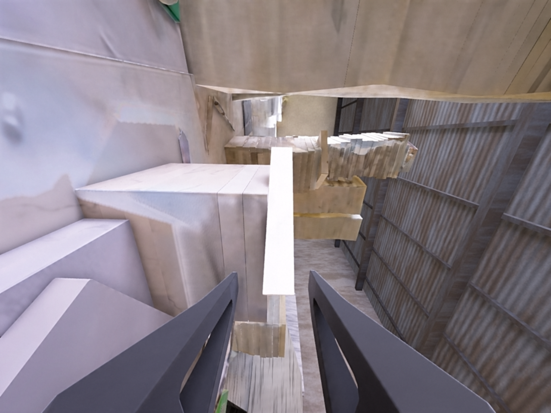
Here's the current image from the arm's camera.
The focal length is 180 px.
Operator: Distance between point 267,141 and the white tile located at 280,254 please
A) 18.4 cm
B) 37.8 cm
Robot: B)
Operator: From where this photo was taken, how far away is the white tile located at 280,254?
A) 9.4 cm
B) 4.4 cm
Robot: A)
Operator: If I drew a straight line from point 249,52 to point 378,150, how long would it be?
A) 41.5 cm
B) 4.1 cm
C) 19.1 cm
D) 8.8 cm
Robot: A)
